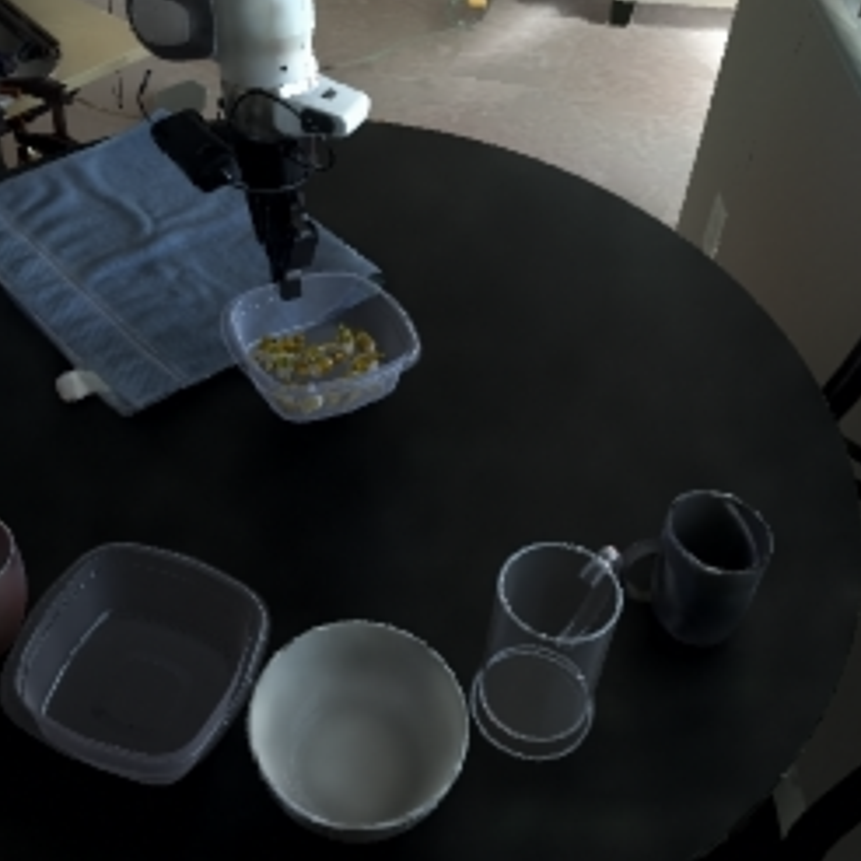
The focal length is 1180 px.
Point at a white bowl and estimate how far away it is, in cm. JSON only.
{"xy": [362, 729], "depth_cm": 90.6}
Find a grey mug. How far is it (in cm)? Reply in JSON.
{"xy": [687, 589], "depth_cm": 94.7}
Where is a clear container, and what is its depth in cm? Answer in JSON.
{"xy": [320, 306], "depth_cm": 120.1}
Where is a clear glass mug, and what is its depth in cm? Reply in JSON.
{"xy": [554, 645], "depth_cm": 81.0}
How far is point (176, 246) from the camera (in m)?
1.334
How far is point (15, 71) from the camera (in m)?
1.616
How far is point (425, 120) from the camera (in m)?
3.008
